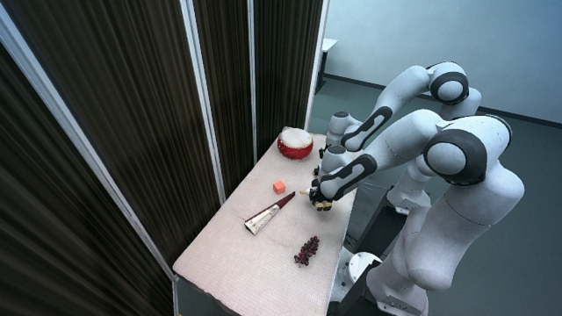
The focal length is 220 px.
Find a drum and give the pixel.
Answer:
(287, 145)

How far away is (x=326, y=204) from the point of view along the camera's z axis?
101.7 cm

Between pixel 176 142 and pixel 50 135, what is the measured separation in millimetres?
494

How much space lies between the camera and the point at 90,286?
573 millimetres

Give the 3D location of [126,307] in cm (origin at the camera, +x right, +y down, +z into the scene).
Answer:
(-52.2, 50.4, 73.4)

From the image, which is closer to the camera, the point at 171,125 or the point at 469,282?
the point at 171,125

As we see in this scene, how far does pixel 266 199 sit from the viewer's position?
3.835 feet

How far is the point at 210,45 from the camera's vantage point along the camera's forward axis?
1034mm

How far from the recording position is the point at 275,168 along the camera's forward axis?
1358mm

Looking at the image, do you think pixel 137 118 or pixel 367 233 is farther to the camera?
pixel 367 233

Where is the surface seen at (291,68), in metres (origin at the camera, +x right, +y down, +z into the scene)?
(0.072, -0.639, 1.561)

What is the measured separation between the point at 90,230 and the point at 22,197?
24.4cm

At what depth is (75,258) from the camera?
54.5 centimetres

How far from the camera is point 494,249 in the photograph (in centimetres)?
175.8

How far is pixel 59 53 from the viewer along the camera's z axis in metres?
0.581

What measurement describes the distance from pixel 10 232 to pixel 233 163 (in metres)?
1.237

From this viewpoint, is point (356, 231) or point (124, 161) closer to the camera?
point (124, 161)

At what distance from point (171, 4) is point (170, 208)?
932mm
